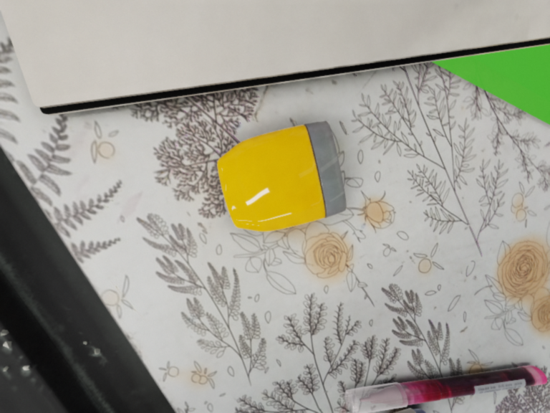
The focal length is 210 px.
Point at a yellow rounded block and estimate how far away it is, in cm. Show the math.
Location: (269, 178)
Endpoints: (258, 135), (282, 229)
Apparent span = sqrt((282 - 258)^2 + (229 - 135)^2) = 97 px
Real span: about 4.2 cm
Distance from the camera = focal length * real span / apparent span = 210 * 4.2 / 97 = 9.1 cm
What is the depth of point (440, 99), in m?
0.122
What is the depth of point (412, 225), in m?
0.126
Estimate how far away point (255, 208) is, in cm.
8.8
